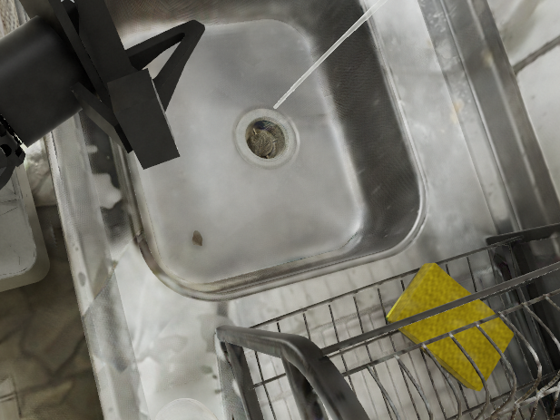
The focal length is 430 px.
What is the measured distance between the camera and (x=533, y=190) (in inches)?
22.46

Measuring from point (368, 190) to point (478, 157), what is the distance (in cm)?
13.9

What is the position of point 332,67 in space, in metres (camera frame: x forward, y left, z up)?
(0.683, -0.073, 0.208)

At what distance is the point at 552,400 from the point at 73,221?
586 millimetres

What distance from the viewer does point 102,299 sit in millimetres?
398

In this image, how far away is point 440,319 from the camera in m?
0.452

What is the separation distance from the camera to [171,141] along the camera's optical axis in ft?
0.753

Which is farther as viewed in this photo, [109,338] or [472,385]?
[472,385]

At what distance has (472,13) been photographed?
60.7 centimetres

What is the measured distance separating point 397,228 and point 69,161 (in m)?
0.403

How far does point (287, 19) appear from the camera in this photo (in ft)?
2.292

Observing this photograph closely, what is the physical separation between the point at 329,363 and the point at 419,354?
1.023 ft

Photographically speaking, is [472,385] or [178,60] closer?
[178,60]

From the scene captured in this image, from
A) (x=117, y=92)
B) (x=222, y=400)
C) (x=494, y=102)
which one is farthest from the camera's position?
(x=494, y=102)

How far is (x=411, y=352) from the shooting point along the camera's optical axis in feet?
1.659

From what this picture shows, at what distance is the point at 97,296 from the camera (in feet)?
1.299

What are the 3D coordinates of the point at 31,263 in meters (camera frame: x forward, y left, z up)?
(0.944, 0.588, -0.124)

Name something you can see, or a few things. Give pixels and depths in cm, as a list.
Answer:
- steel sink basin (347, 83): 66.1 cm
